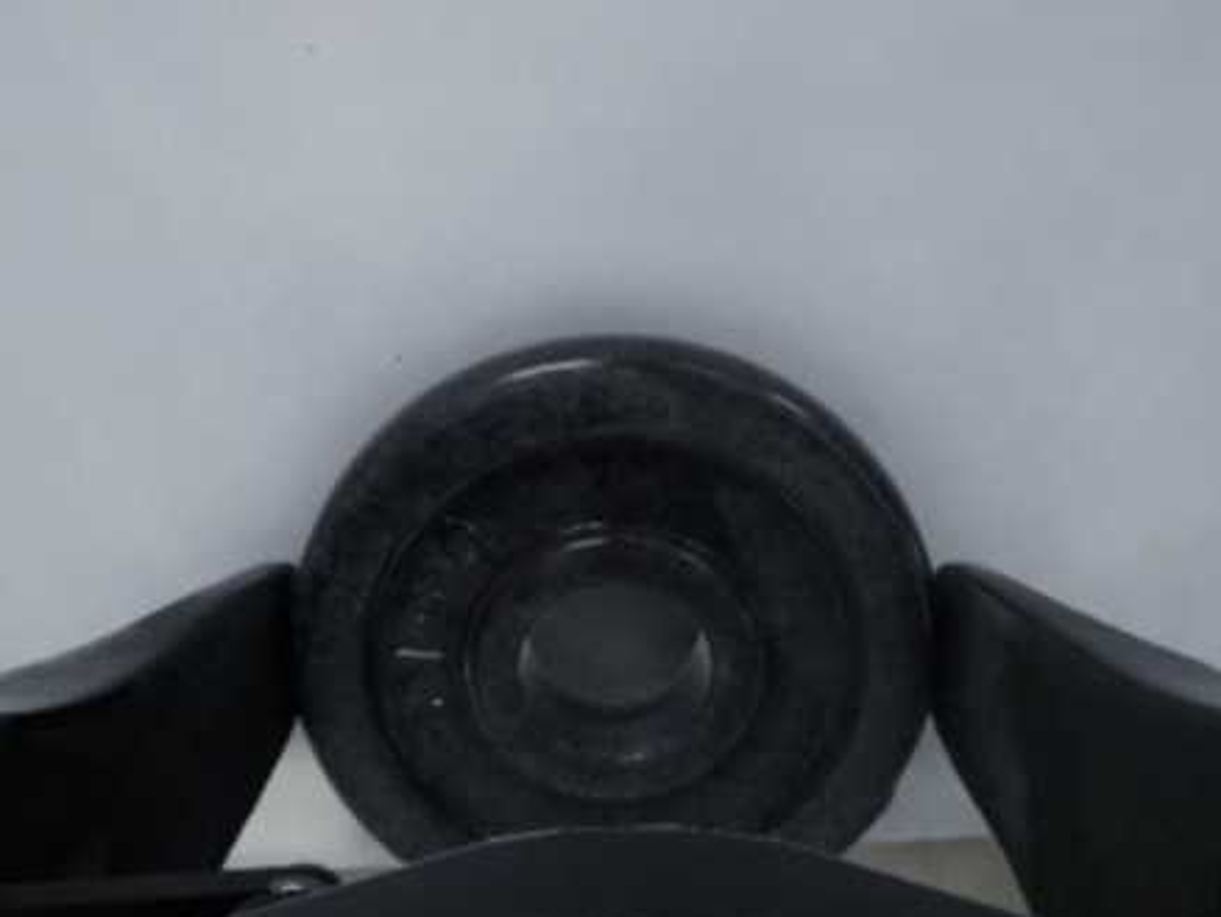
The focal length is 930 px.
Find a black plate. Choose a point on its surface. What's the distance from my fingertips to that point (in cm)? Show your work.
Where the fingertips would meet: pixel (613, 633), depth ≈ 14.3 cm
Black plate: pixel (801, 617), depth ≈ 13.1 cm
Ahead = object depth − fingertip depth = 13.1 − 14.3 = -1.2 cm
Right of the fingertips ≈ 2.7 cm
Down from the fingertips ≈ -0.5 cm
Straight-line distance = √(ahead² + right² + down²) = √((-1.2)² + 2.7² + (-0.5)²) = 3.0 cm
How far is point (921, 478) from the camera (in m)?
0.152
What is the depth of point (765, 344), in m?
0.144
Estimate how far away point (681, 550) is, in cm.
12.6
